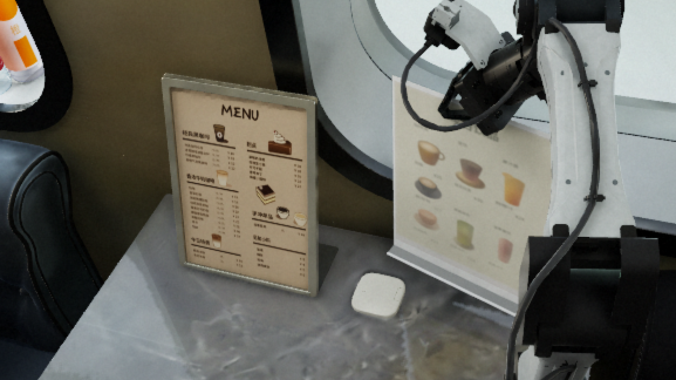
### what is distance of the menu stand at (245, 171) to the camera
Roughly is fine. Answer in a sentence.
It's roughly 106 centimeters from the lens.

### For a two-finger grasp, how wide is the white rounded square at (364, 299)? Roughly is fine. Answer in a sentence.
It measures about 7 centimeters.

